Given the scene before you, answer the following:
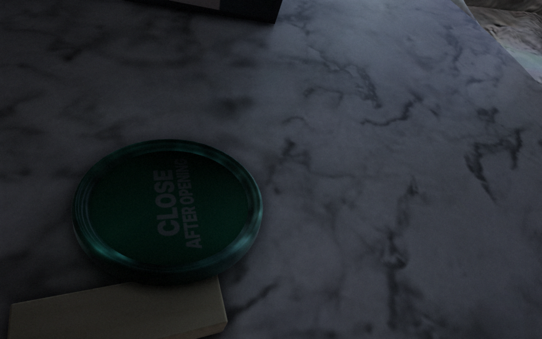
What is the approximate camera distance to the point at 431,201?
235 mm

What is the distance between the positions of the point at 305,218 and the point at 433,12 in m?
0.335

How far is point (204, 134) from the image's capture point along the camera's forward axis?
0.729 feet

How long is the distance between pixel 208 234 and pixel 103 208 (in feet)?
0.159

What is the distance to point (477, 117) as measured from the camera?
0.306 meters

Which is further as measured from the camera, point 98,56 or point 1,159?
point 98,56

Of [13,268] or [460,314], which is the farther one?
[460,314]

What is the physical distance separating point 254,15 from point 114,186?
19.7 centimetres

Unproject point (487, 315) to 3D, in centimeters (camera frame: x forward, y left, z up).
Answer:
(19.5, -11.4, -7.7)

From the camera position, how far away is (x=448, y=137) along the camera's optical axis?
0.280 metres

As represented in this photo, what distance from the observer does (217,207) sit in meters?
0.179

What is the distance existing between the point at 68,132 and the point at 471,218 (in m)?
0.245

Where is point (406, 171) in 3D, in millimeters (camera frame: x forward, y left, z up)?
(246, -91, -2)

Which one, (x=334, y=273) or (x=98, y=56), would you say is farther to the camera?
(x=98, y=56)

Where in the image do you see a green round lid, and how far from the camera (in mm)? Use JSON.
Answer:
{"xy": [170, 204], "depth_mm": 175}

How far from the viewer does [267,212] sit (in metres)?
0.200

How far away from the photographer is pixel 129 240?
0.156 metres

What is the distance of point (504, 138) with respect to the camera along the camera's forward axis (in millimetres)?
298
